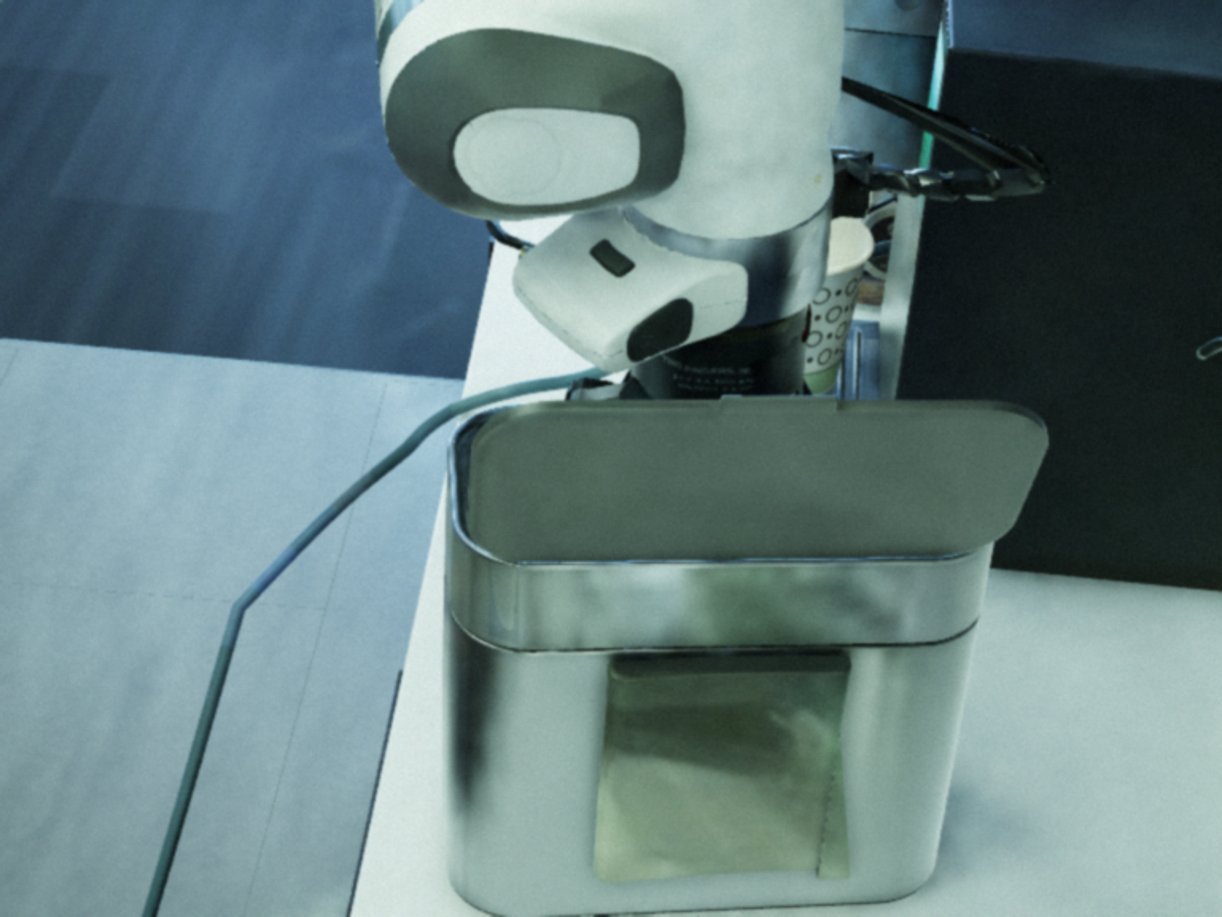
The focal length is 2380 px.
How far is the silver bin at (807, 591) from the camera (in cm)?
106.9
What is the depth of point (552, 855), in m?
1.106
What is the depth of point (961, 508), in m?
1.010
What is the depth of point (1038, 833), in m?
1.215
